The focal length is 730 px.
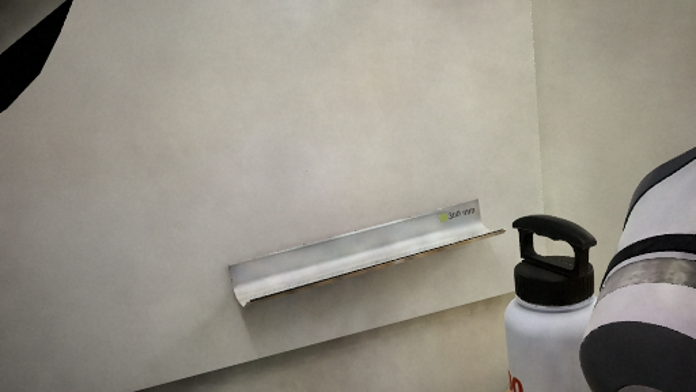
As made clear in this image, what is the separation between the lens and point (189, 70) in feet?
2.363

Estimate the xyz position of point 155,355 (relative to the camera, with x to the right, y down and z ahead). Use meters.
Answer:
(-0.199, 0.165, 0.754)

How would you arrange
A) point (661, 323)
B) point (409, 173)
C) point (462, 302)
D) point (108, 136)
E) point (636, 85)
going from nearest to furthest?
point (661, 323), point (108, 136), point (409, 173), point (462, 302), point (636, 85)

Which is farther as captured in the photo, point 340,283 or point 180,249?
point 340,283

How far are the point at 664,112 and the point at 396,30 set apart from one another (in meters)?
0.421

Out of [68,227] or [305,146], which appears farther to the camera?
[305,146]

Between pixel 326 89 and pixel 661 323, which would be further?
pixel 326 89

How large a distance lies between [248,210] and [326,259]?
0.346 feet

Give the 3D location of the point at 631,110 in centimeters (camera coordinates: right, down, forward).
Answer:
(37.2, -11.1, 95.7)

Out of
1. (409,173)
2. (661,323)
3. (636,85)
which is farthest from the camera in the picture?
(636,85)

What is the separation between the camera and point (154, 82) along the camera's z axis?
71.0cm

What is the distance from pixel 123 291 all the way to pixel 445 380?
41.6cm

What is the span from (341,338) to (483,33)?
1.269 feet

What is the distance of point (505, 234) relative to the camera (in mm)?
885

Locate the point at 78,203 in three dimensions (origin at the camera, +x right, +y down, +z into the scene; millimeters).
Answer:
(-260, 7, 703)

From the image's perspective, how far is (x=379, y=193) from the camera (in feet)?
2.677

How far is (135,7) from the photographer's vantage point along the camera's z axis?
693 millimetres

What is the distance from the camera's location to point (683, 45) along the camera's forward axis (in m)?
0.972

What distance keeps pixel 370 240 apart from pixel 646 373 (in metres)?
0.475

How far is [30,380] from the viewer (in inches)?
28.08

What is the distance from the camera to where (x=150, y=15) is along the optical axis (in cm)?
69.9

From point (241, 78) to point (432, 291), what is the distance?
0.335m

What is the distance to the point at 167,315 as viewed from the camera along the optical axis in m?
0.752
